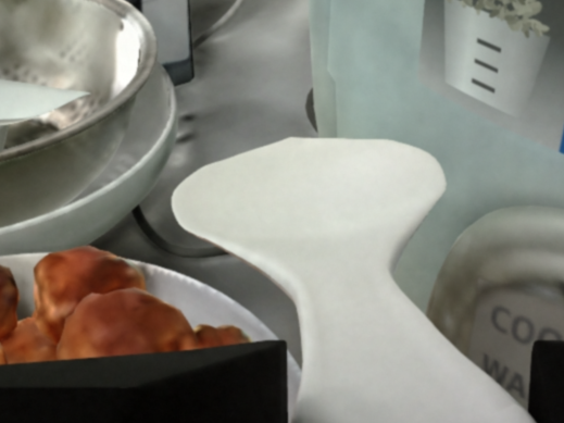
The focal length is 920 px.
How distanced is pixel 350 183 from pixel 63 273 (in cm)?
15.1

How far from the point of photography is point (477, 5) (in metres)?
0.255

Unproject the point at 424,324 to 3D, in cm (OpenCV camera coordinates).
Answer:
(2.2, 1.7, 13.8)

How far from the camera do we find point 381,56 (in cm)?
30.6

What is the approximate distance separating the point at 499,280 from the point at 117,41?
0.321 meters

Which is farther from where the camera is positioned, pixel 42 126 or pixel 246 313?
pixel 42 126

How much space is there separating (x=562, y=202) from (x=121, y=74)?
325 millimetres

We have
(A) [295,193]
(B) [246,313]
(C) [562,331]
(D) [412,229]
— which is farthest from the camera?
(B) [246,313]

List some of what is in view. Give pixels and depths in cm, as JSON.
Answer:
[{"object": "white plastic rice scoop", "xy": [330, 221], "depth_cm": 21.8}]

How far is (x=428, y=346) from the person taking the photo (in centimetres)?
13.1

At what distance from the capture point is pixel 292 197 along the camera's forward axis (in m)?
0.244

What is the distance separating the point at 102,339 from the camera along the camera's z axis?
1.036 ft

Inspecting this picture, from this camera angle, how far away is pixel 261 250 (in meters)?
0.191

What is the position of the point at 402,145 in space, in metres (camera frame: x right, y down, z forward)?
(0.034, -0.019, 0.260)

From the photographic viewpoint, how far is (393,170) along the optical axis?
245 millimetres

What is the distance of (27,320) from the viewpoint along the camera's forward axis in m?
0.364

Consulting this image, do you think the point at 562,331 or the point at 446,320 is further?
the point at 446,320

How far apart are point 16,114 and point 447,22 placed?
29.5 cm
